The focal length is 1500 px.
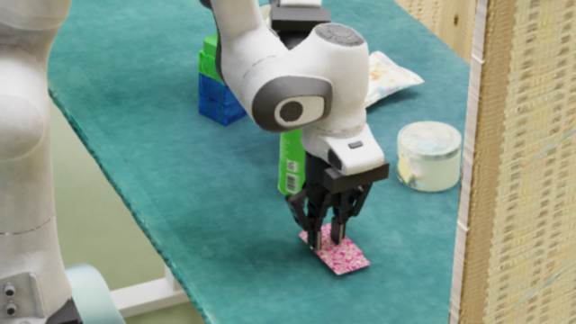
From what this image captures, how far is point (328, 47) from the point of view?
1.98m

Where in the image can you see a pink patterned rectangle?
(351, 258)

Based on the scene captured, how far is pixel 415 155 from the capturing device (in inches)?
90.94

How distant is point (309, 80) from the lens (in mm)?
1978

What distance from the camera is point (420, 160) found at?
7.586 ft

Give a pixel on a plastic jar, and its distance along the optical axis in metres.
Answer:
[439,173], 2.322 metres

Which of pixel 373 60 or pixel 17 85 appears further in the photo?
pixel 373 60

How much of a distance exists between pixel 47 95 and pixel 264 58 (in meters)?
0.31

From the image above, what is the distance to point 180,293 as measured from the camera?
3.27 m

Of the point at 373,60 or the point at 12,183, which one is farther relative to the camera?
the point at 373,60

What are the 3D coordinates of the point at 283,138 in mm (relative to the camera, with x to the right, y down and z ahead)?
(-7, -36, 2270)

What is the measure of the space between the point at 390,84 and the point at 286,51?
537mm

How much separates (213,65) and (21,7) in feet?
2.27

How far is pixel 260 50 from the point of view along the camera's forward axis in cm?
201.9

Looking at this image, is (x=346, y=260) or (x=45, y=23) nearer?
(x=45, y=23)

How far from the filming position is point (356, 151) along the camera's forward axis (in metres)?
2.04

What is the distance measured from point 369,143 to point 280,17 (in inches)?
13.51

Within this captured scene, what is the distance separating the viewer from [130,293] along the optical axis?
325.8 centimetres

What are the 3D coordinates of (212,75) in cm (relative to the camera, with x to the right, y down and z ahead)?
(-12.2, -14.2, 245.2)
